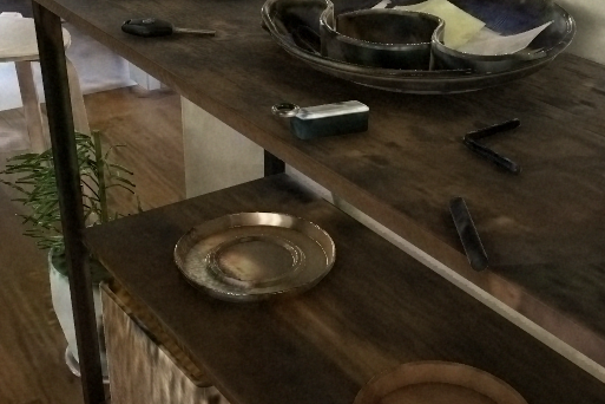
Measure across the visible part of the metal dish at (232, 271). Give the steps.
True span ~ 20.4 cm
Opposite edges: (173, 257), (334, 257)
Span in the image = 334 - 173 = 161 px
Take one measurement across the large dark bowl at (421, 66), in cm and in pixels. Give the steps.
True span ~ 27.2 cm
Opposite edges: (261, 27), (571, 40)
Span in the image = sqrt((571 - 261)**2 + (40 - 27)**2) = 310 px
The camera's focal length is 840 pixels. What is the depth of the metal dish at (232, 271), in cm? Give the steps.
Distance from the camera = focal length * true span / span in the image = 840 * 20.4 / 161 = 106.4 cm
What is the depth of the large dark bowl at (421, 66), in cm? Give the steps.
Distance from the camera = focal length * true span / span in the image = 840 * 27.2 / 310 = 73.7 cm
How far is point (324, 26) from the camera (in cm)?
69.9
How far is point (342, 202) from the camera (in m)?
1.246
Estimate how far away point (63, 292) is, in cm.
140.6
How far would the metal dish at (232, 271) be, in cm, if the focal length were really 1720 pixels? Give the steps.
Distance from the camera = focal length * true span / span in the image = 1720 * 20.4 / 161 = 217.9 cm
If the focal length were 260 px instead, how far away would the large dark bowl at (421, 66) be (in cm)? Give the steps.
Distance from the camera = focal length * true span / span in the image = 260 * 27.2 / 310 = 22.8 cm
